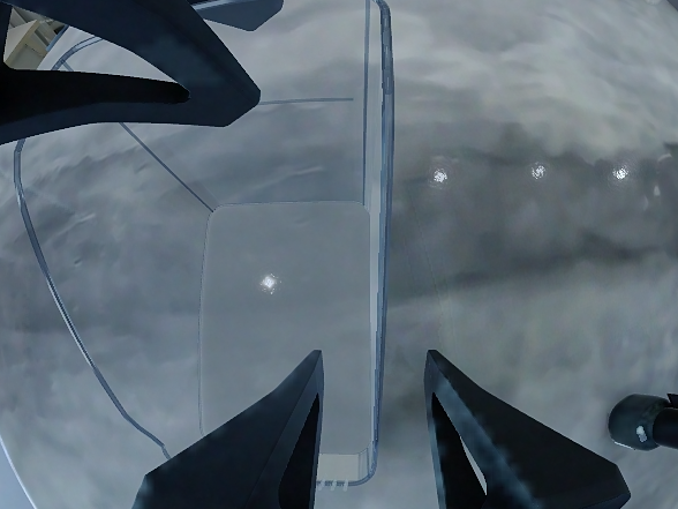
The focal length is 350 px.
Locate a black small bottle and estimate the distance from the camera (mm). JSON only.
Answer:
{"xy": [625, 428], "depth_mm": 121}

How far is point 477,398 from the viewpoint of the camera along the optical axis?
2.77 inches

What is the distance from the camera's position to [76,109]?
0.054 m

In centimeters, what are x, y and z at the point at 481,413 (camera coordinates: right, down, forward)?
(2.9, 3.3, 6.3)

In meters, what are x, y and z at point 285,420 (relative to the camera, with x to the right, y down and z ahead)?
(-0.011, 0.033, 0.064)

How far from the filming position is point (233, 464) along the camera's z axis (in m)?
0.049

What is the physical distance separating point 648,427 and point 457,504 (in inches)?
4.94

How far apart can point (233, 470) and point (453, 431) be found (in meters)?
0.071

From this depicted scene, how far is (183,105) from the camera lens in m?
0.066

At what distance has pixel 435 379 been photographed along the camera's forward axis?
9.5 cm

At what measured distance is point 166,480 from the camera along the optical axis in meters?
0.042

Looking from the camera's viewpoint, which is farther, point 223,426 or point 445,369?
point 445,369

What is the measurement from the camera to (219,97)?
2.61 inches

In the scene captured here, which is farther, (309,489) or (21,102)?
(309,489)

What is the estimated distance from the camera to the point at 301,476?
0.085 metres

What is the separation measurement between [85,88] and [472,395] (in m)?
0.110

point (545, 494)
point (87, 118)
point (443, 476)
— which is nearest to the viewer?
point (545, 494)

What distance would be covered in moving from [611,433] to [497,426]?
0.511 ft
